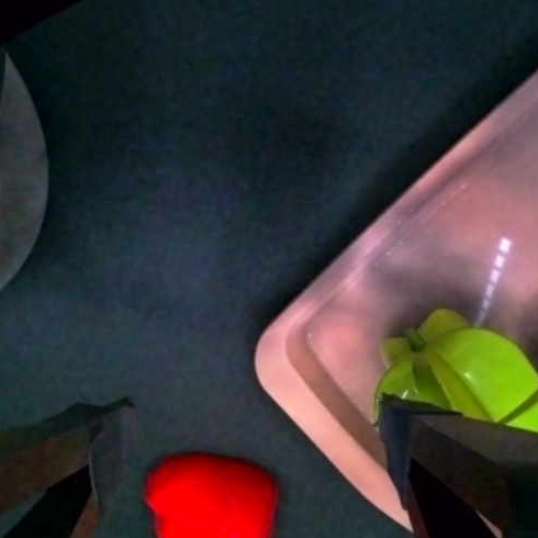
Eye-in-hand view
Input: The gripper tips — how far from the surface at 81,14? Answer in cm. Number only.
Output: 11.9
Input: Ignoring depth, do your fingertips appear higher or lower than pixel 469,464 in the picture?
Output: higher
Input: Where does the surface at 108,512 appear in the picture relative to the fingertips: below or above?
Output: below
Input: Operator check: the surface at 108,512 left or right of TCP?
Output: left
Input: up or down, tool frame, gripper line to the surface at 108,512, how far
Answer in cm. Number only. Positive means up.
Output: -7.2
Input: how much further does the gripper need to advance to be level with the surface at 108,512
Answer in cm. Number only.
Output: 4.4
